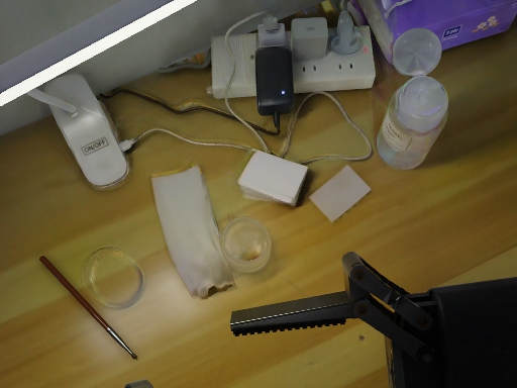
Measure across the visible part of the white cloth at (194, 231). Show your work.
Real size: about 5.7 cm
Edge pixels: (165, 241), (217, 225)
Size in the image = sqrt((217 - 165)^2 + (241 - 225)^2) = 54 px
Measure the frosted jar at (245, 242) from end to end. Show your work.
Real size: about 5.9 cm
Edge pixels: (245, 216), (245, 272)
Size in the image = 272 - 216 = 56 px
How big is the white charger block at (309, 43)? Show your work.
Real size: about 4.6 cm
Edge pixels: (309, 18), (309, 58)
Size in the image = 58 - 18 = 40 px
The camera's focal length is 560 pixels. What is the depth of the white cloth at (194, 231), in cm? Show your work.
Distance from the camera = focal length * real size / size in the image = 560 * 5.7 / 54 = 59.1 cm
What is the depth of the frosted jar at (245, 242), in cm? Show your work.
Distance from the camera = focal length * real size / size in the image = 560 * 5.9 / 56 = 59.0 cm
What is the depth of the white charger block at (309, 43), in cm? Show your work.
Distance from the camera = focal length * real size / size in the image = 560 * 4.6 / 40 = 64.4 cm
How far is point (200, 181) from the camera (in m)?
0.626
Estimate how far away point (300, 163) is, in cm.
63.5
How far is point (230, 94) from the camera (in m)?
0.656
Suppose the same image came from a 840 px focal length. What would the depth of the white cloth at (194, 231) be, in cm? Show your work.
Distance from the camera = focal length * real size / size in the image = 840 * 5.7 / 54 = 88.7 cm
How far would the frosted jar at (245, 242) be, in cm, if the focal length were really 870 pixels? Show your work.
Distance from the camera = focal length * real size / size in the image = 870 * 5.9 / 56 = 91.7 cm
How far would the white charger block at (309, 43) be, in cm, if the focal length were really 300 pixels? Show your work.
Distance from the camera = focal length * real size / size in the image = 300 * 4.6 / 40 = 34.5 cm
